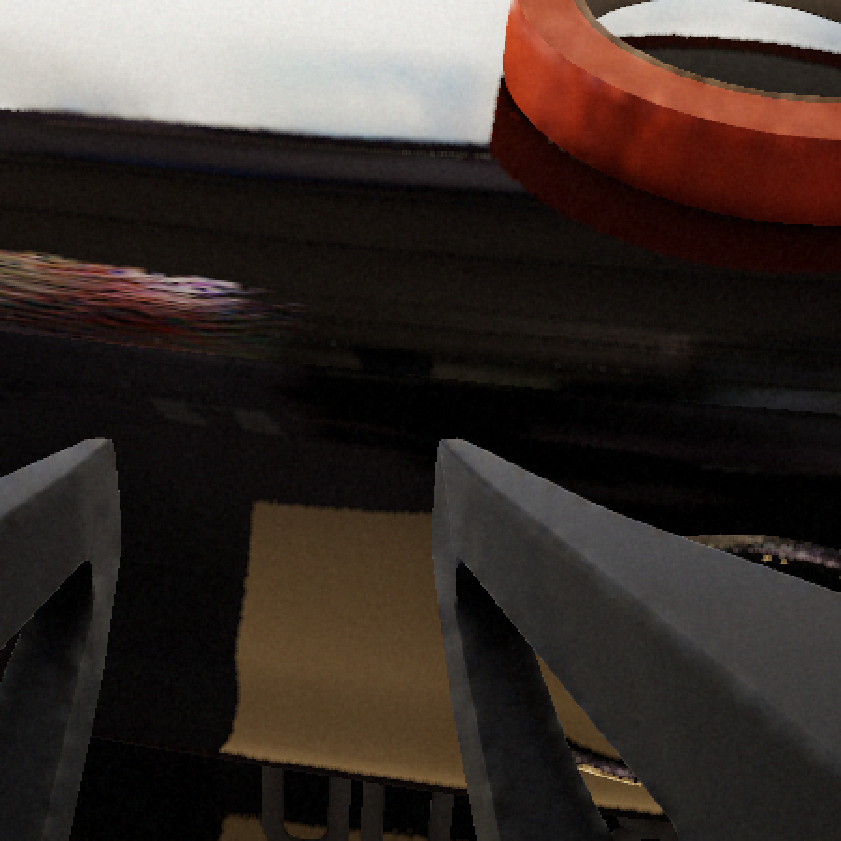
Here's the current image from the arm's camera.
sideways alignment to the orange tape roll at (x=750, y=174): 79mm to the right.
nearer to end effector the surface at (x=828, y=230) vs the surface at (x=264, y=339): The surface at (x=264, y=339).
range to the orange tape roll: 150mm.
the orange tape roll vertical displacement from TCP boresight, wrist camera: 21mm up.
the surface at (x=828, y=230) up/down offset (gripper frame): 11mm up.
